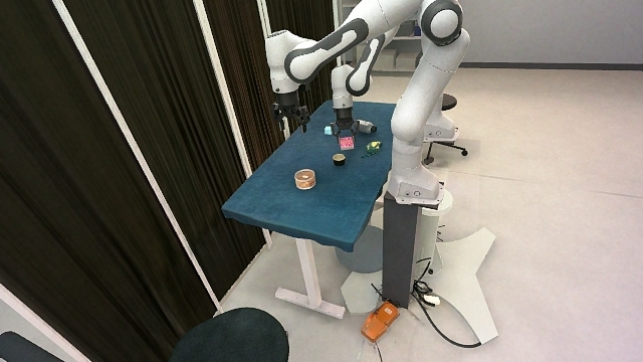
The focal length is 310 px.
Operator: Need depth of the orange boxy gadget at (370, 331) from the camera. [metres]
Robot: 1.54m
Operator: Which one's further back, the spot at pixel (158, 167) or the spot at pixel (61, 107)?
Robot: the spot at pixel (158, 167)
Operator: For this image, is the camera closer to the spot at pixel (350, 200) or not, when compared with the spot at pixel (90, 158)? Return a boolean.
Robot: false
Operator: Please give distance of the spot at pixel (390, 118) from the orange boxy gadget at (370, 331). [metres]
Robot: 1.16m
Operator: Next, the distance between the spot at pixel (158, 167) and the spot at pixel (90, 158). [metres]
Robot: 0.26m
